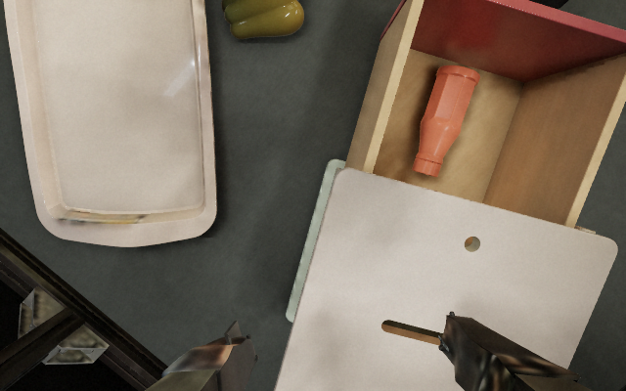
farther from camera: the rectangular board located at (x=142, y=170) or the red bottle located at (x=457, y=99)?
rectangular board
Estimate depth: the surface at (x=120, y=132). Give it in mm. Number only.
261
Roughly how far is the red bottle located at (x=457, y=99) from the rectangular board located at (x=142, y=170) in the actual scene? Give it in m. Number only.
0.247
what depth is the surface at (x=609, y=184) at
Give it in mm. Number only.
269
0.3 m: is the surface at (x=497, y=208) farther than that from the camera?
no
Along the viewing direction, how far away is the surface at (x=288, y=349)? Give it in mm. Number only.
173
